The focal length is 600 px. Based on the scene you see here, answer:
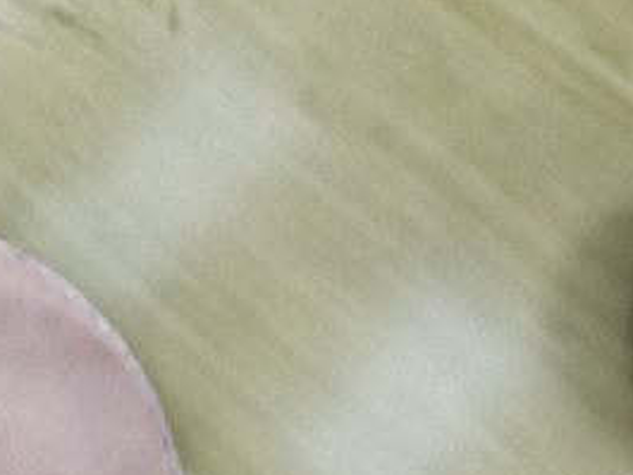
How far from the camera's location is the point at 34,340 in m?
0.175

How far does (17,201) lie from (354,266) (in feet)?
0.389

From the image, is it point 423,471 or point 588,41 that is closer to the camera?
point 423,471

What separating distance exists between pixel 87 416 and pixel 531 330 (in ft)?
0.489

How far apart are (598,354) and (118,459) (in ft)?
0.527

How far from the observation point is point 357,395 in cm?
20.1

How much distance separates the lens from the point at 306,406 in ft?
0.645

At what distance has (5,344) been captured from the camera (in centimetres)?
17.4

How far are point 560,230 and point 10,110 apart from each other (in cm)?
19.8

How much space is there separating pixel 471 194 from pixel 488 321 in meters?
0.044

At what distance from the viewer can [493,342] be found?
0.216 m

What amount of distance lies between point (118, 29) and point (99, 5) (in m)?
0.013

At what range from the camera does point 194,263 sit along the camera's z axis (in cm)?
19.9

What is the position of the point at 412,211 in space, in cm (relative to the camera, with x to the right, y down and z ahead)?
(3.0, -0.9, 22.2)

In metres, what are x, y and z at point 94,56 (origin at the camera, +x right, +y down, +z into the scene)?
(-0.083, -0.067, 0.209)

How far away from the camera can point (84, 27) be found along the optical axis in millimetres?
211

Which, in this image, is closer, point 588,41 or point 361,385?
point 361,385

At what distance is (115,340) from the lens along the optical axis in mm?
104

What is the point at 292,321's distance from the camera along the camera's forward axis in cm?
20.2

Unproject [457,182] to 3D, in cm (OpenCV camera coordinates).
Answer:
(4.6, -1.9, 22.8)
